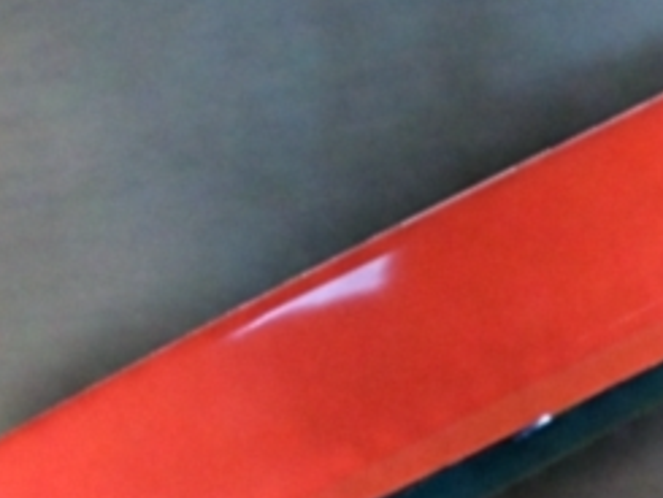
Q1. Find the depth of the red stapler near (315, 388).
A1. 210 millimetres

Q2. depth of the spot at pixel (71, 98)
A2. 269 millimetres

Q3. Determine the distance from the red stapler near (315, 388) to the spot at pixel (58, 125).
A3. 72 millimetres

